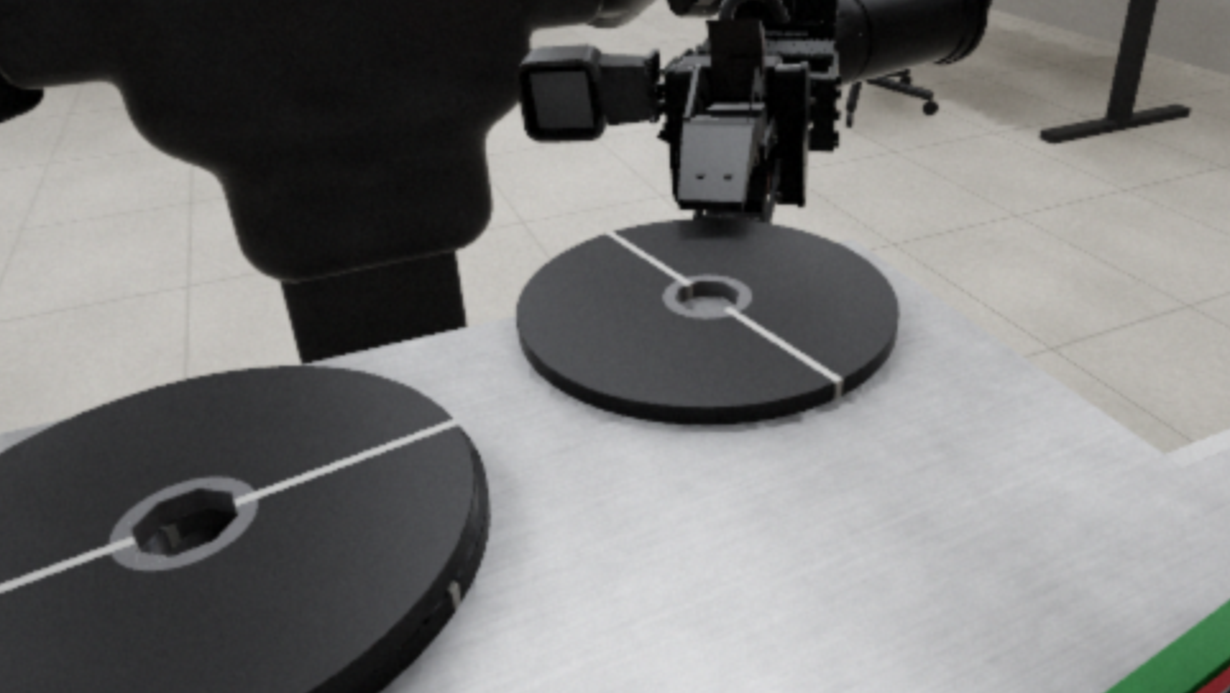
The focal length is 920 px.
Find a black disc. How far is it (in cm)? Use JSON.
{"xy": [834, 305], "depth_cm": 33.5}
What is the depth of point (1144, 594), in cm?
22.4
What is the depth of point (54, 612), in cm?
20.3
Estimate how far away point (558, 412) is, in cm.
29.0
